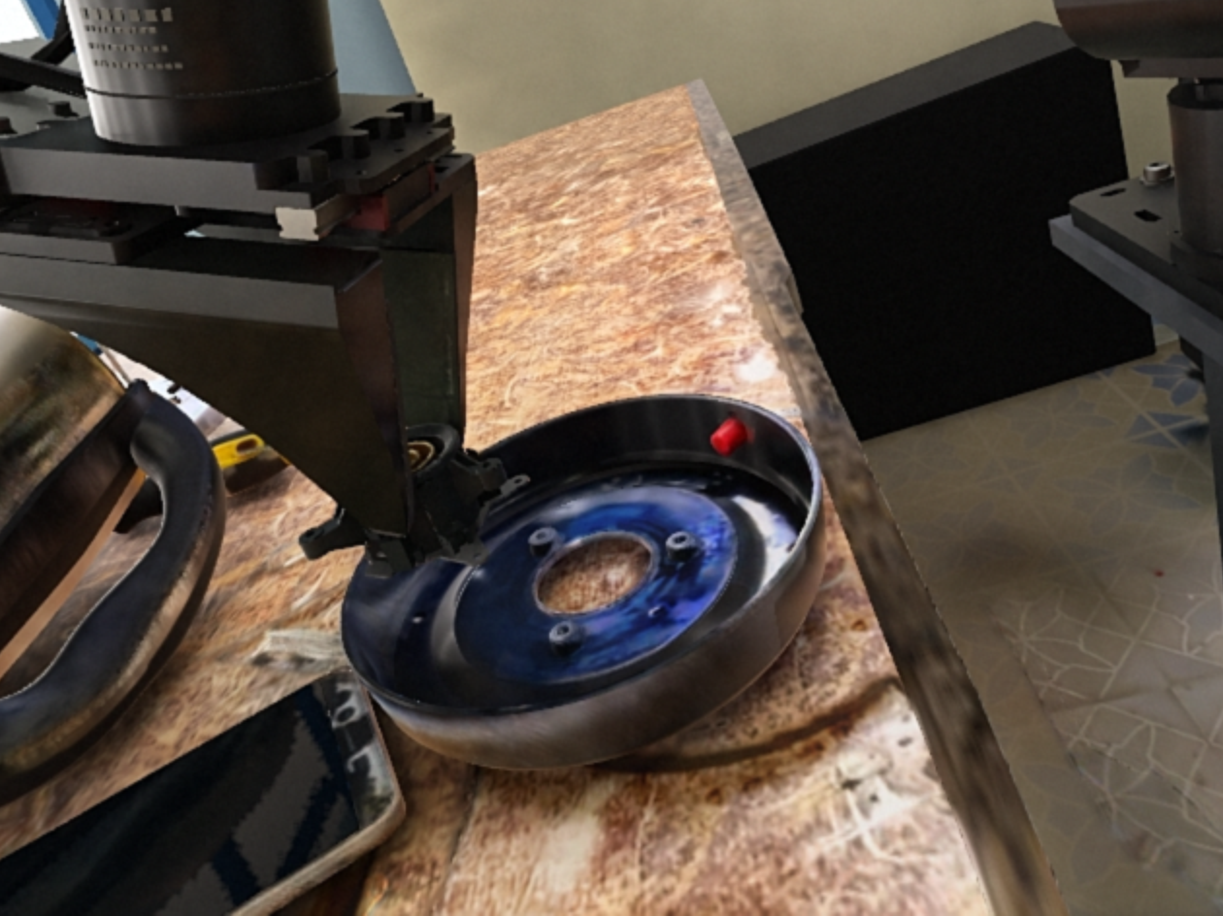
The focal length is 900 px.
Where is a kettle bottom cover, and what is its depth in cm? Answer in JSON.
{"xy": [736, 482], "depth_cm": 31.5}
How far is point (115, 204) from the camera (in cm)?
22.5
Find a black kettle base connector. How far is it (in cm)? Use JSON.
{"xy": [466, 499], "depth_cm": 25.2}
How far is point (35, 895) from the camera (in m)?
0.240
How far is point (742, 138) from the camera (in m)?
2.059
